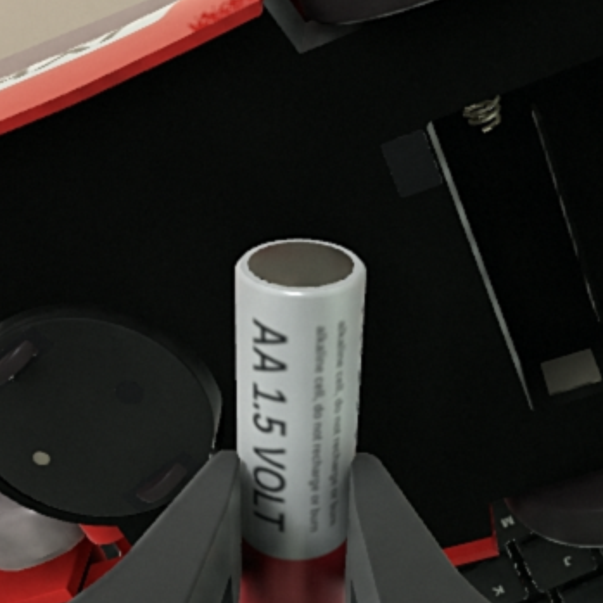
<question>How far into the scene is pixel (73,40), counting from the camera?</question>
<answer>approximately 0.198 meters</answer>
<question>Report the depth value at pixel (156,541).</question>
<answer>approximately 0.086 meters</answer>
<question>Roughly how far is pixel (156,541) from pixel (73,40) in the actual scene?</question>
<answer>approximately 0.139 meters</answer>
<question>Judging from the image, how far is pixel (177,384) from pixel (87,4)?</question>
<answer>approximately 0.811 meters</answer>
